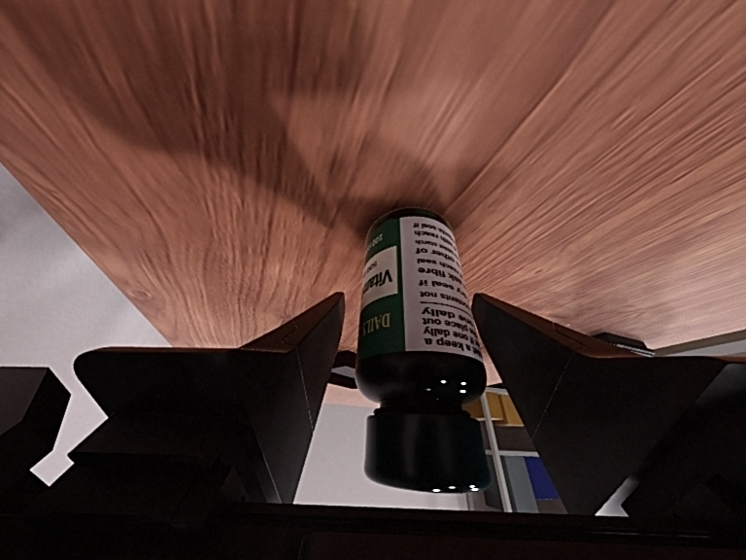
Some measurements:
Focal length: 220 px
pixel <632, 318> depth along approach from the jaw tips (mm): 78
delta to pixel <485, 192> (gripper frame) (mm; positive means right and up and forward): (35, 50, 18)
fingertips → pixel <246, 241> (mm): 107
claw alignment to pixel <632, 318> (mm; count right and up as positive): (214, -59)
